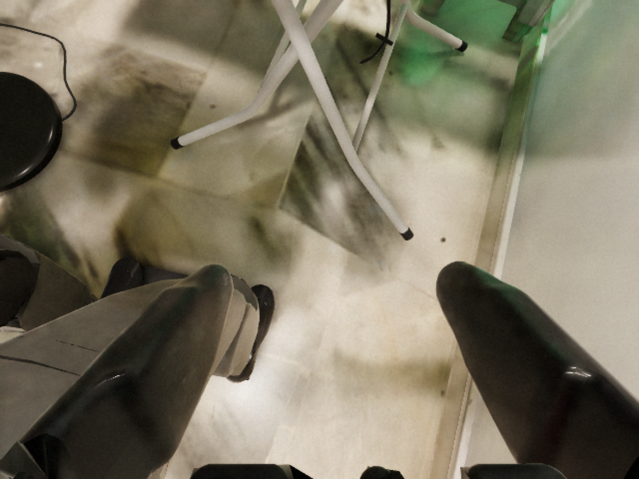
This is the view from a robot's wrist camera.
| closest to lens, the surface at [536, 343] or the surface at [590, 350] | surface at [536, 343] |
| the surface at [138, 242] camera distance (millimeters) | 695 |
| measured distance the surface at [138, 242] to the surface at [288, 303] (millimeters) | 373 |
| the surface at [591, 322] camera distance (millimeters) | 422 |
| the surface at [288, 303] camera range (millimeters) | 688 |
| range the surface at [536, 343] to the surface at [7, 130] (millimeters) | 1025 |
